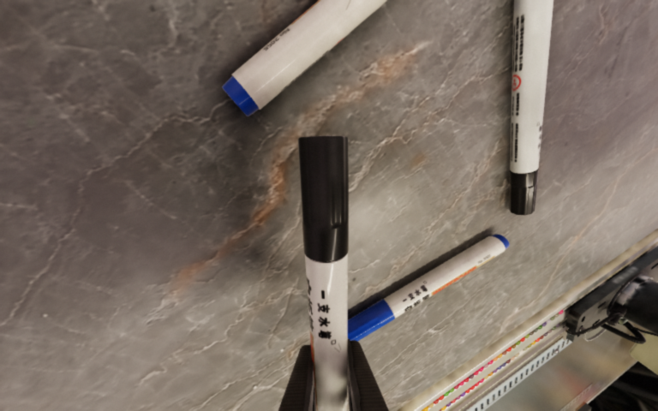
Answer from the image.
Prompt: What's the straight-line gap from fingertip to the blue pen cap @ (362, 326)?
Response: ~52 millimeters

